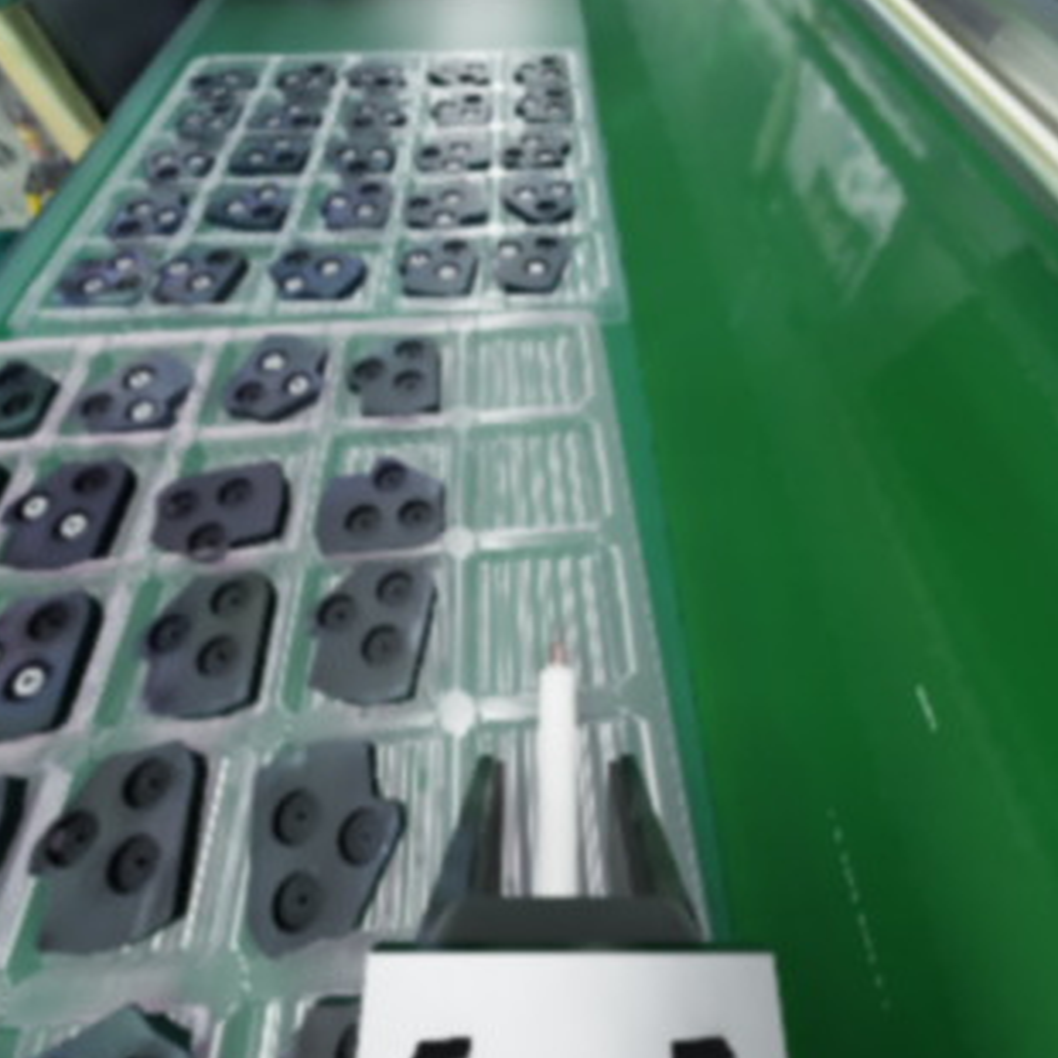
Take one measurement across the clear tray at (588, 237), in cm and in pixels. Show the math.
True span ≈ 30.0 cm
Opposite edges: (92, 198), (603, 184)
Span in pixels = √((603 - 92)² + (198 - 184)²) = 511 px
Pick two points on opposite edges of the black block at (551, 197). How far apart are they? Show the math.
True span ≈ 4.2 cm
Opposite edges: (505, 197), (576, 197)
Span in pixels = 576 - 505 = 71 px
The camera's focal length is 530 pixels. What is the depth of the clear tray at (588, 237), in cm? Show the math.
Distance from the camera = focal length · true span / span in pixels = 530 · 30.0 / 511 = 31.1 cm
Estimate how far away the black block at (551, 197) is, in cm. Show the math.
Distance from the camera = focal length · true span / span in pixels = 530 · 4.2 / 71 = 31.4 cm
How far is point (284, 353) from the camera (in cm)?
24.3
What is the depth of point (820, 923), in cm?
14.6
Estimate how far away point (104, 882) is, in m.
0.141
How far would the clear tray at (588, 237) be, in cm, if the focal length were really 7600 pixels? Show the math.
Distance from the camera = focal length · true span / span in pixels = 7600 · 30.0 / 511 = 446.2 cm
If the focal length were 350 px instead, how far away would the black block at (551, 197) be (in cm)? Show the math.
Distance from the camera = focal length · true span / span in pixels = 350 · 4.2 / 71 = 20.7 cm
